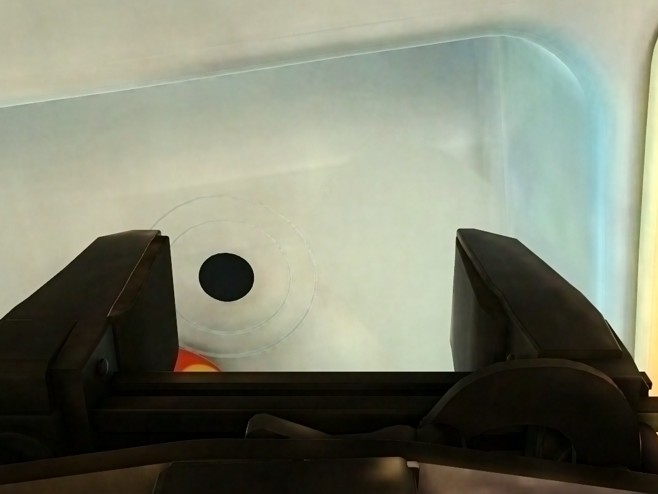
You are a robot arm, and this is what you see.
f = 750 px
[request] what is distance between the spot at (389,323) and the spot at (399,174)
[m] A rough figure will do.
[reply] ~0.05 meters.
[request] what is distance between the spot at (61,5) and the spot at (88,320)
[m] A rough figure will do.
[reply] ~0.08 meters.
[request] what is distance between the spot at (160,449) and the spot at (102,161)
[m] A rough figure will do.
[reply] ~0.16 meters.
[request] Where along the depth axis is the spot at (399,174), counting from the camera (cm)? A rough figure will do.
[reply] ~24 centimeters.
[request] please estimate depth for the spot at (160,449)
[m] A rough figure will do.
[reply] ~0.09 meters.
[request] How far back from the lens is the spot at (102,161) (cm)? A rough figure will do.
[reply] ~23 centimeters.
